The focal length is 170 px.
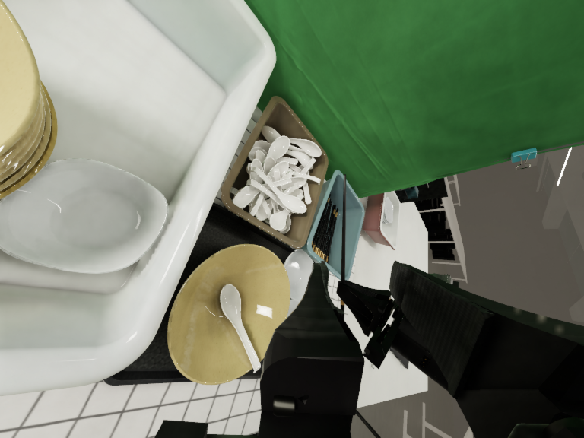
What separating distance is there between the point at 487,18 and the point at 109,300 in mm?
633

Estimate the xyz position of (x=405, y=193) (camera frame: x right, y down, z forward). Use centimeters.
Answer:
(67.7, -15.2, 102.3)

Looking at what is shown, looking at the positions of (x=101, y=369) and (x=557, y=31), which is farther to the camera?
(x=557, y=31)

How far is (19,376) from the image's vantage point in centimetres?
11.7

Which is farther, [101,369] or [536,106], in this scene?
[536,106]

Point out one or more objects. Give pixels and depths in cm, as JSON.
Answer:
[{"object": "pink bin", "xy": [375, 214], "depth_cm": 80.0}, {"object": "white spoon", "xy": [234, 309], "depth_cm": 34.7}]

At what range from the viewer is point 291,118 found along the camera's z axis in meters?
0.422

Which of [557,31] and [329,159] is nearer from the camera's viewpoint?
[557,31]

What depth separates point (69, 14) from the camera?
0.239 meters

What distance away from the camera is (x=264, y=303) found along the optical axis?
0.376m

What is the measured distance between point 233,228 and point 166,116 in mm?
236

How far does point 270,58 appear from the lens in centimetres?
30.1

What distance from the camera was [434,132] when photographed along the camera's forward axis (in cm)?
38.6

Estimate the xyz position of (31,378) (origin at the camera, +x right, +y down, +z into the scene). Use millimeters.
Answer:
(-183, 112, 120)

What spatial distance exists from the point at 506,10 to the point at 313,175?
0.379m

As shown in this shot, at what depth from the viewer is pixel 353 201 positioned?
62.3 centimetres

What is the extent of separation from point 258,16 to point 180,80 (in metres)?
0.182

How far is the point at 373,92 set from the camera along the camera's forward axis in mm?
352
